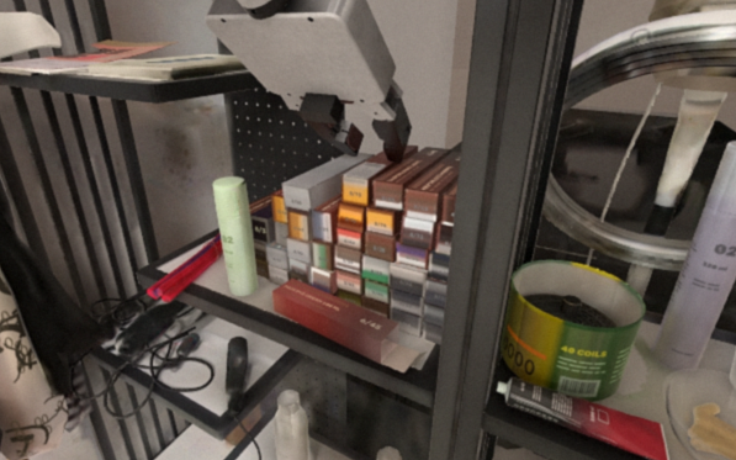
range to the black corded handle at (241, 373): 892 millimetres
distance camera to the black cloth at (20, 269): 734 millimetres
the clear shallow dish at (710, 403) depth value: 469 millimetres
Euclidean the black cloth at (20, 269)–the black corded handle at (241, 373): 460 millimetres
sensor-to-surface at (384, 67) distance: 399 millimetres
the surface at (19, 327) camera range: 757 millimetres
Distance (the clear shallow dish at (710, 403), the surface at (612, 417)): 121 millimetres
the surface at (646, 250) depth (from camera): 787 millimetres
